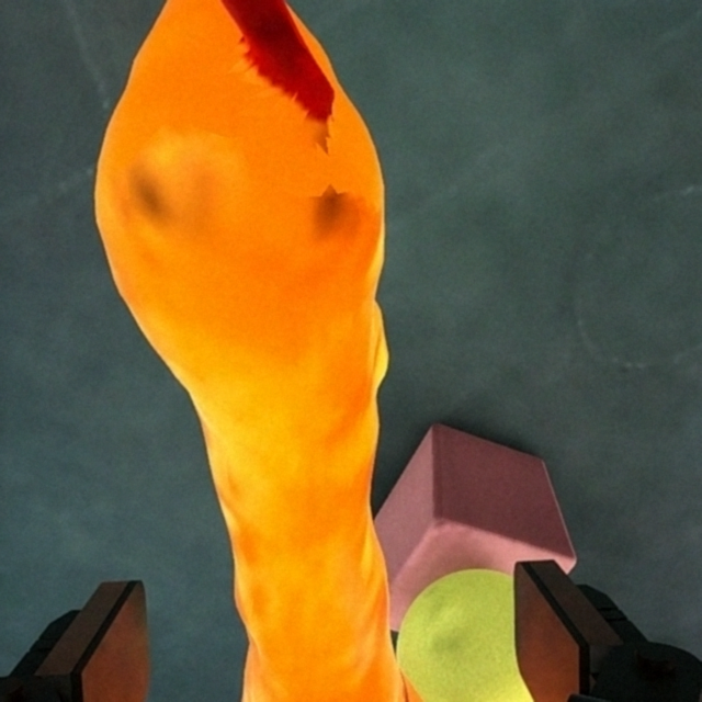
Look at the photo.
<question>sideways and vertical correction to aim the gripper at the spot at pixel (434, 664)?</question>
<answer>39 millimeters to the right and 77 millimeters down to line up with the spot at pixel (434, 664).</answer>
<question>Does the spot at pixel (507, 455) lie closer than 200 millimeters to the tips of the claw? (Y/N)</question>
<answer>N</answer>
<question>I need the approach-axis distance from the fingertips to the spot at pixel (490, 540).</question>
<answer>I'd say 171 millimeters.</answer>
<question>Which way is the spot at pixel (490, 540) from the gripper, left or right?</question>
<answer>Easy: right.</answer>
<question>200 millimeters forward along the gripper axis — would that still leave it short of the spot at pixel (434, 664)? (Y/N)</question>
<answer>N</answer>
